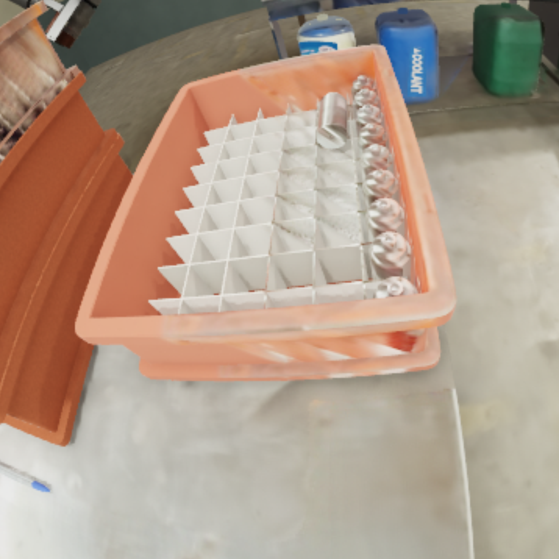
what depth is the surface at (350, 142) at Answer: 454 mm.
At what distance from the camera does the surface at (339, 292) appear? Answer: 351 mm.
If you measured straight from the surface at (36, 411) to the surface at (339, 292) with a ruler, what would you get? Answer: 381 mm.
